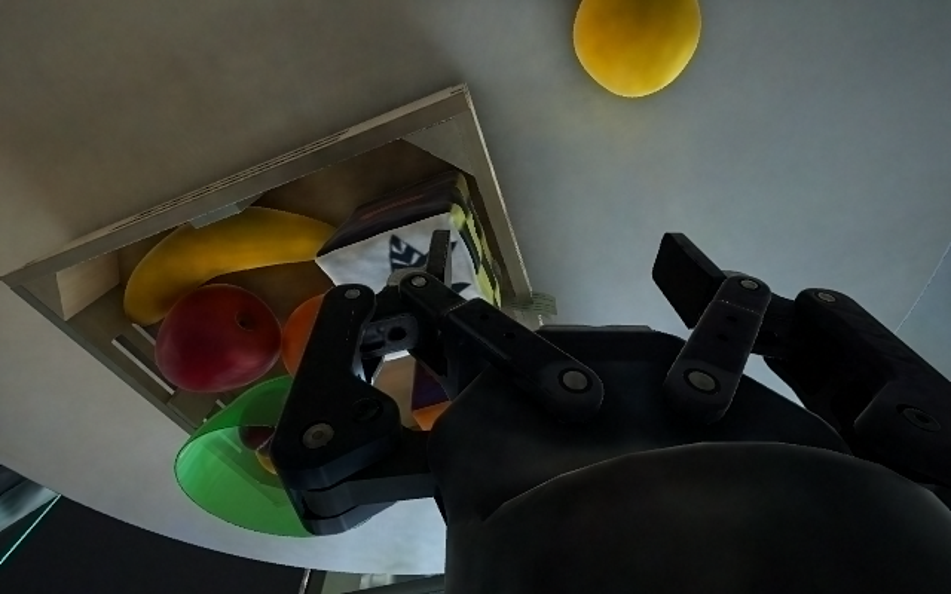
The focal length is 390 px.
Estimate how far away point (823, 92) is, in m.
0.234
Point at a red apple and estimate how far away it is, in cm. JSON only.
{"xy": [226, 321], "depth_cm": 25.2}
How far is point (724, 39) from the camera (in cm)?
21.8
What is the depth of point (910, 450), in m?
0.074
